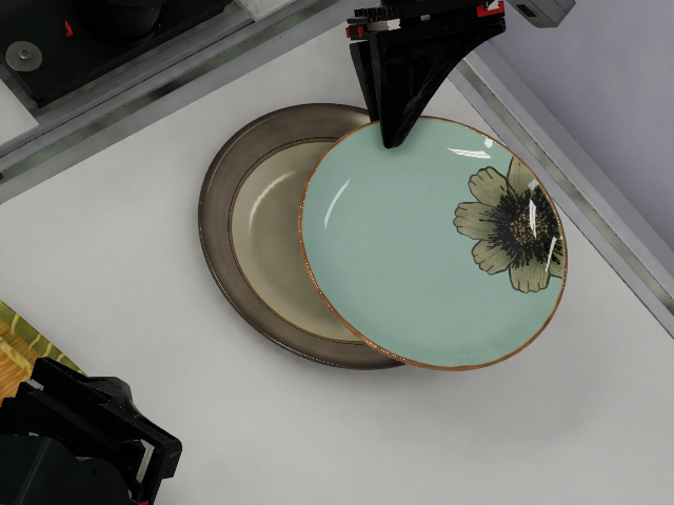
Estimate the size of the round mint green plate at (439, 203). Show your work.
Physical span ≈ 19.8 cm
Edge pixels: (333, 144), (531, 341)
Span in the image = √((531 − 333)² + (341 − 144)²) = 279 px
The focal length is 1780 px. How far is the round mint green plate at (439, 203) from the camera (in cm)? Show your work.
Distance from the camera = focal length × physical span ÷ span in the image = 1780 × 19.8 ÷ 279 = 126.3 cm
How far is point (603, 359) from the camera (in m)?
1.378
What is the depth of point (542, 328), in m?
1.242
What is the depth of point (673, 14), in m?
1.335
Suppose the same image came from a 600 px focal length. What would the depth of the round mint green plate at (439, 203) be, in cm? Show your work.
Distance from the camera = focal length × physical span ÷ span in the image = 600 × 19.8 ÷ 279 = 42.6 cm
